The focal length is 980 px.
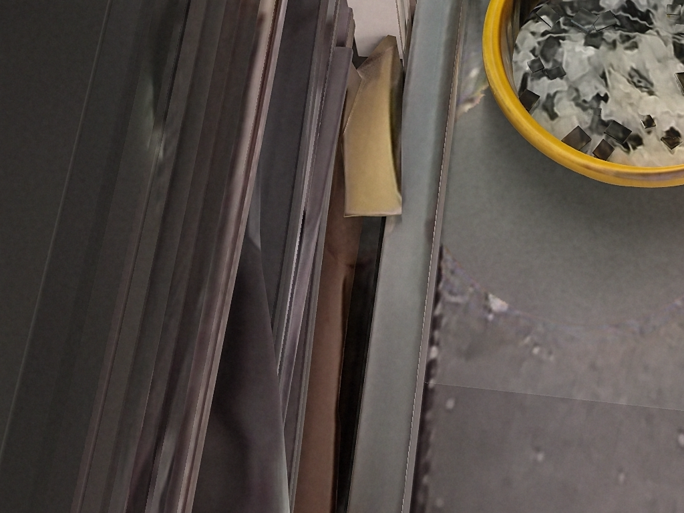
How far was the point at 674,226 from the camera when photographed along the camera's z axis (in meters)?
0.782

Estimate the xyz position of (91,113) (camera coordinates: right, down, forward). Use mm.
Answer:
(-94, -54, 368)

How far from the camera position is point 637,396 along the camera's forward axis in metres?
0.742

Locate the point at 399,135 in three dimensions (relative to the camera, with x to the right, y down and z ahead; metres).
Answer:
(0.043, -0.091, 0.735)

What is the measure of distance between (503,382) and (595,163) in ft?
0.590

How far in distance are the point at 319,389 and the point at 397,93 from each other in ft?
0.755

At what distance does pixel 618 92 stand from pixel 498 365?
236mm

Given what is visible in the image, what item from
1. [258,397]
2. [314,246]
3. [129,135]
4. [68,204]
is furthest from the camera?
[314,246]

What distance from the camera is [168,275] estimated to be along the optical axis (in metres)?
0.455

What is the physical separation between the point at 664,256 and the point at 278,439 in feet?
1.278

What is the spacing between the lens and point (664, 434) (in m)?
0.731

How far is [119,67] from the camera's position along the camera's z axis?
38.9 cm

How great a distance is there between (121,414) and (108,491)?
32mm

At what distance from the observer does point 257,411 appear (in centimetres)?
53.5

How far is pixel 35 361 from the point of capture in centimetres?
34.1

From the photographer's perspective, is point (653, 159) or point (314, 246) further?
point (653, 159)

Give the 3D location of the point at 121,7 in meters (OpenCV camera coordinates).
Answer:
(-0.087, -0.098, 0.388)

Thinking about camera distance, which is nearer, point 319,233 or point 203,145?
point 203,145

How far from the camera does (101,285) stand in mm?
387

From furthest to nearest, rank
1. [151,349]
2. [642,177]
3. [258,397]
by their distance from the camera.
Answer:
[642,177]
[258,397]
[151,349]

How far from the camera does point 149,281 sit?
43.6 centimetres

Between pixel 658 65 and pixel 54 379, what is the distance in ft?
1.967

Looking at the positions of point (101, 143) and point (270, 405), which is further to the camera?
point (270, 405)
